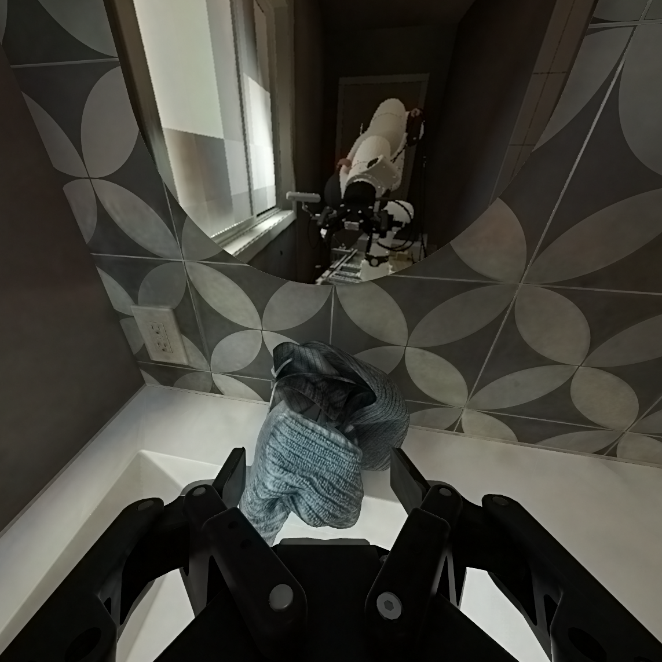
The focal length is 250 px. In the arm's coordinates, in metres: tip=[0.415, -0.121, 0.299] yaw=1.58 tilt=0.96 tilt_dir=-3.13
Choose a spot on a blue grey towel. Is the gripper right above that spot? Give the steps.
Blue grey towel: at (322, 468)
Where the gripper would land: (310, 613)
Error right in the picture ~ 0.007 m
Error up in the picture ~ 0.033 m
Picture right, in the arm's axes = (cos(yaw), sin(yaw)) = (cos(1.58), sin(1.58)) = (-0.009, 1.000)
Picture up, in the arm's axes = (-sin(yaw), cos(yaw)) = (-1.000, -0.009)
Move = error right * picture right + error up * picture up = 0.007 * (-0.009, 1.000) + 0.033 * (-1.000, -0.009) = (-0.033, 0.007) m
New position = tip + move = (0.415, -0.121) + (-0.033, 0.007) = (0.382, -0.114) m
Distance to move = sqrt((-0.033)**2 + 0.007**2) = 0.034 m
Lined up (within 0.02 m)? 0.034 >= 0.02, so no
